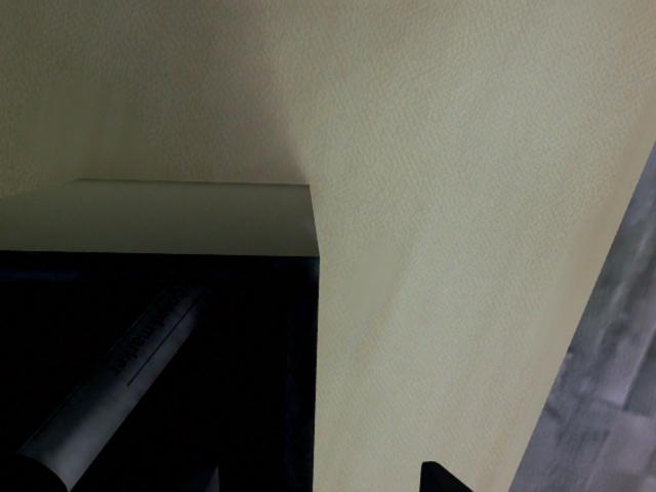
please estimate depth for the point at (x=155, y=480)
No need to be exact. Tell me briefly. Answer: Looks like 7 inches.
So which is further, the point at (x=89, y=209) or the marker @ (x=179, y=309)? Tell me briefly. Answer: Probably the marker @ (x=179, y=309).
For the point at (x=105, y=343) and the point at (x=9, y=217), whose distance to the camera is larger? Tell me briefly. Answer: Farther: the point at (x=105, y=343)
Need the farther of the point at (x=197, y=247) and the point at (x=236, y=362) from the camera. Tell me briefly. Answer: The point at (x=236, y=362) is further.
The point at (x=215, y=232): more than 10 inches from the lens or not? (Y/N) Answer: N.
what's the real distance the marker @ (x=179, y=309) to the point at (x=89, y=209)
No need to be exact. Tell me briefly. Answer: They're about 2 inches apart.
